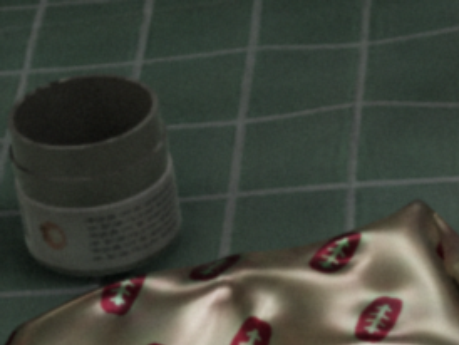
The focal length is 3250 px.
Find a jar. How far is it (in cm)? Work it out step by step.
Location: (74, 131)
Edge pixels: (76, 75), (111, 274)
Size in the image = √((111 − 76)² + (274 − 75)²) = 202 px
Physical size ≈ 6.5 cm
Depth = focal length × physical size / size in the image = 3250 × 6.5 / 202 = 104.6 cm
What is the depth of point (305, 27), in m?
1.114
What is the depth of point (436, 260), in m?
0.886
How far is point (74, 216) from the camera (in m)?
0.976
